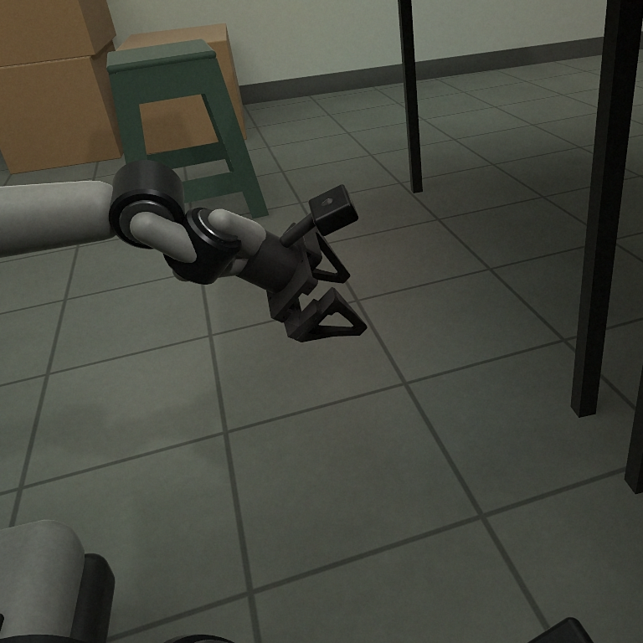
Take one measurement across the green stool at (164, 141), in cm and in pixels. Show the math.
Actual size ≈ 31.6 cm
Edge pixels: (124, 155), (236, 117)
Size in pixels = √((236 - 124)² + (155 - 117)²) = 118 px
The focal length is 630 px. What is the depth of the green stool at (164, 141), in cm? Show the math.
Depth = focal length · actual size / size in pixels = 630 · 31.6 / 118 = 168.7 cm
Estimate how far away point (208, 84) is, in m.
1.688
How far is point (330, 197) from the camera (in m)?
0.634
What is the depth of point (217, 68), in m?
1.681
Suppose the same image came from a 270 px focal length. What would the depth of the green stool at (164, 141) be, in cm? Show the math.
Depth = focal length · actual size / size in pixels = 270 · 31.6 / 118 = 72.3 cm
